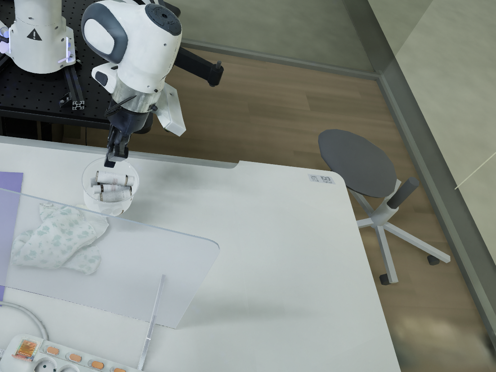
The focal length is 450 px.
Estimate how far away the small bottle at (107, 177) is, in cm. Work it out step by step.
Physical size ≈ 6.5 cm
Endpoints: (95, 176), (127, 180)
Size in pixels = sqrt((127 - 95)^2 + (180 - 176)^2) = 32 px
Depth = focal length * physical size / size in pixels = 450 * 6.5 / 32 = 91.4 cm
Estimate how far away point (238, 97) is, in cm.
256.2
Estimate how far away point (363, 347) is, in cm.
98.9
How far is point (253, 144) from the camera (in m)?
2.35
